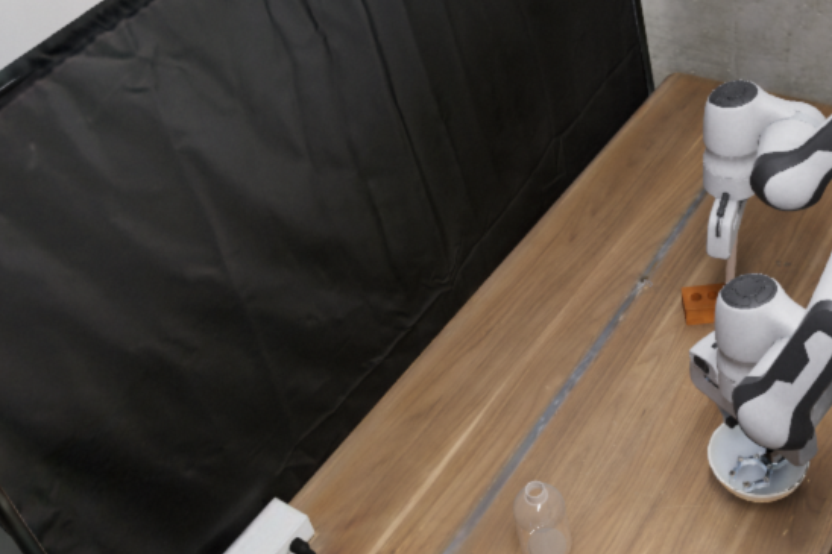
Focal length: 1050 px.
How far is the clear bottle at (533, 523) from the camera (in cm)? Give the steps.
Physical span ~ 7.1 cm
Edge pixels: (516, 527), (567, 517)
Span in pixels = sqrt((567 - 516)**2 + (527 - 517)**2) = 52 px
Depth = focal length * physical span / span in pixels = 1050 * 7.1 / 52 = 143.4 cm
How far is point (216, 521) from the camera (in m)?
1.492
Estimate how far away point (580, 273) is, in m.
1.932
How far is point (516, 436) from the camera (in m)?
1.656
